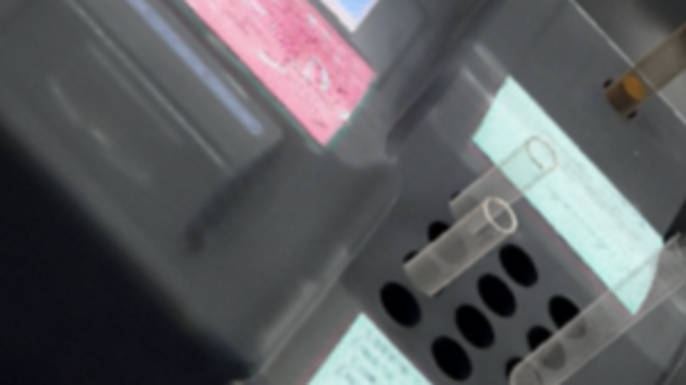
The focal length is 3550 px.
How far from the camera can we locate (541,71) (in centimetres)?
113.2

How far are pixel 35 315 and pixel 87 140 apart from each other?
0.049m

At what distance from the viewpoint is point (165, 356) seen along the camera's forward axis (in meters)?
0.925

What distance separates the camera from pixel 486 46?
43.85 inches

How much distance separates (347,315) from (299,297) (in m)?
0.024

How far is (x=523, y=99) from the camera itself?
1.106 metres

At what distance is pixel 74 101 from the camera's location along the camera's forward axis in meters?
0.933

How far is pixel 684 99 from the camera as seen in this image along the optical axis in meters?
1.330

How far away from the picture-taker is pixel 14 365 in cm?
94.6

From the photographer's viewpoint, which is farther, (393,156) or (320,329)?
(393,156)

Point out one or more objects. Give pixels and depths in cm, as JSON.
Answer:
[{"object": "test tube", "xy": [648, 74], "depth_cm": 114.3}]

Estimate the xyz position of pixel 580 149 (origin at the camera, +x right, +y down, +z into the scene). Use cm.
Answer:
(7.5, -1.4, 111.6)

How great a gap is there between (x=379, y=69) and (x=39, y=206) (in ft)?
0.589

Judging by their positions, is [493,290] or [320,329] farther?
[493,290]

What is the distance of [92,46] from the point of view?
0.949 meters

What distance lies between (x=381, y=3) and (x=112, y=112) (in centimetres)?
19.0

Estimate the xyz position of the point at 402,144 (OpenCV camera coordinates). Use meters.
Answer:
(0.017, -0.014, 1.027)

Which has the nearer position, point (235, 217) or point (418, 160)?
point (235, 217)
